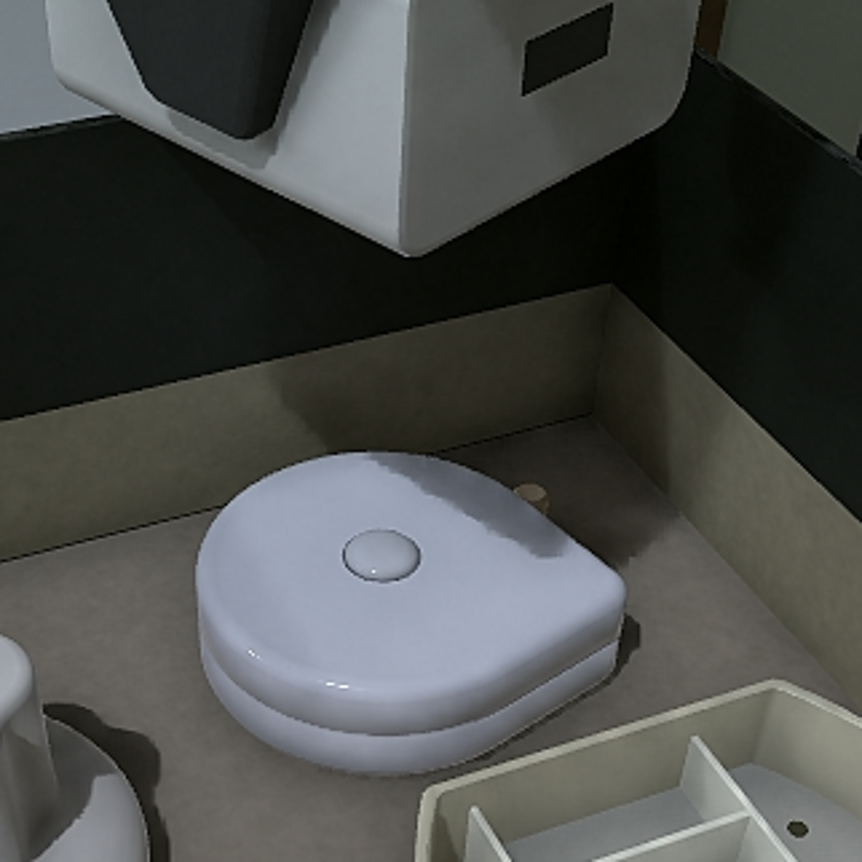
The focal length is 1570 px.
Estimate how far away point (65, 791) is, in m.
0.18
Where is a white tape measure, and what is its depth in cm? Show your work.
Position in the image: (357, 675)
Endpoints: (198, 614), (623, 614)
Apparent size = 623 - 198 = 425 px
Real size ≈ 5.6 cm
Distance from the camera = focal length · real size / apparent size = 1570 · 5.6 / 425 = 20.7 cm
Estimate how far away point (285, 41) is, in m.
0.13
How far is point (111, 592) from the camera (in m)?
0.23
